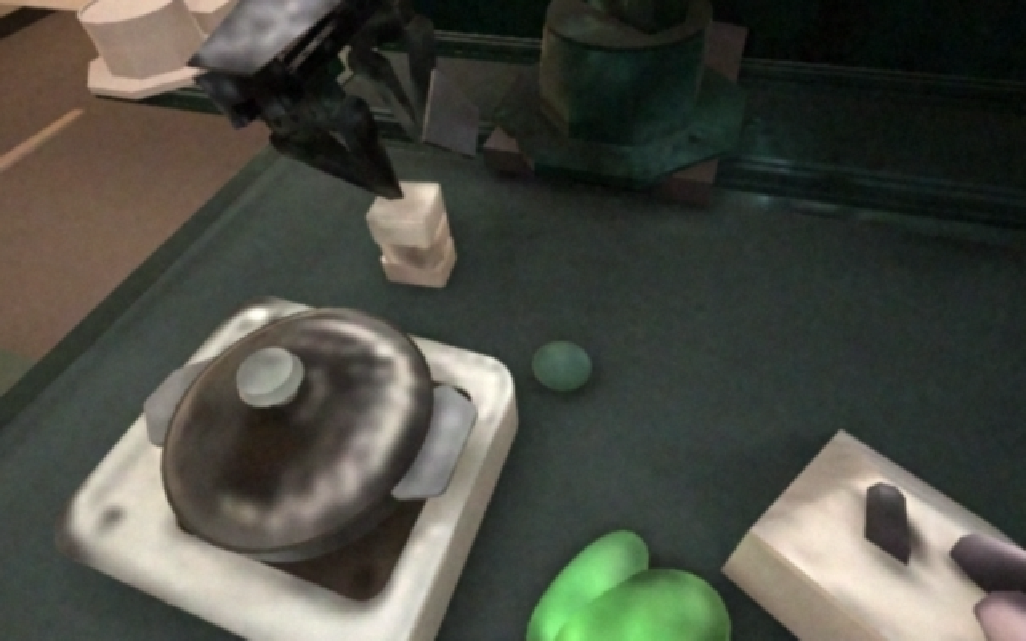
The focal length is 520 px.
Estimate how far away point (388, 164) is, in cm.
28.3
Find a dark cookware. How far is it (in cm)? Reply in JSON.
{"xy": [258, 412], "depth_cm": 21.2}
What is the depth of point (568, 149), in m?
0.41
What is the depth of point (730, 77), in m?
0.47
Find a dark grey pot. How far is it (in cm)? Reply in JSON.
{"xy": [460, 415], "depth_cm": 22.4}
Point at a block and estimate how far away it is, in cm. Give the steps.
Position in the image: (416, 223)
Opposite edges: (367, 211), (442, 215)
Apparent size = √((442 − 367)² + (215 − 211)²) = 75 px
True size ≈ 4.8 cm
Depth = focal length × true size ÷ apparent size = 520 × 4.8 ÷ 75 = 33.3 cm
